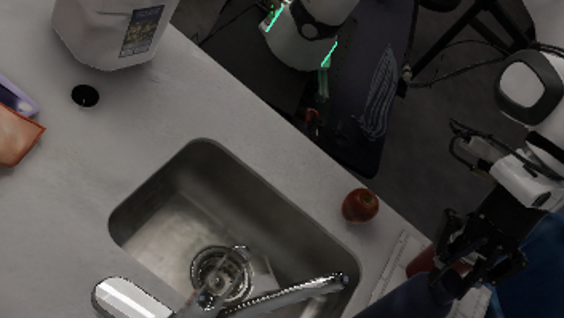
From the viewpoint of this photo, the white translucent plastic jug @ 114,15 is 978 mm away.
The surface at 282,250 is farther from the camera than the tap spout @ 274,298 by 353 mm.
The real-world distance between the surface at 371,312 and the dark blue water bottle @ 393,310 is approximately 56 mm.
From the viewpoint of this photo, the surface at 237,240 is 1196 mm away.
